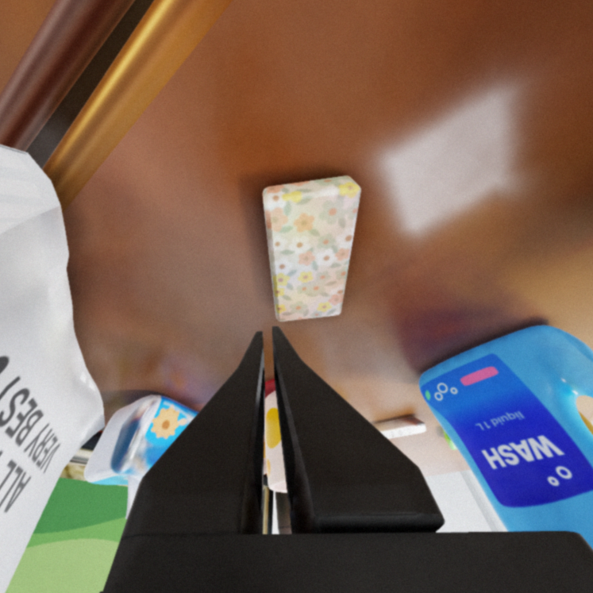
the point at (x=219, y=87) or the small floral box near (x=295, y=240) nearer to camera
The point at (x=219, y=87)

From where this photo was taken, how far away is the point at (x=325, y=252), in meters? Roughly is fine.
0.16 m

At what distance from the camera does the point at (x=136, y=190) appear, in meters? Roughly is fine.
0.13 m

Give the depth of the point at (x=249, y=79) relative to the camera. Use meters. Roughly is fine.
0.11 m

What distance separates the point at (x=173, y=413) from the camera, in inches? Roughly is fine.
12 in

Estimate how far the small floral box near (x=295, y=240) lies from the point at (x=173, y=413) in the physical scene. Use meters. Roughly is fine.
0.29 m

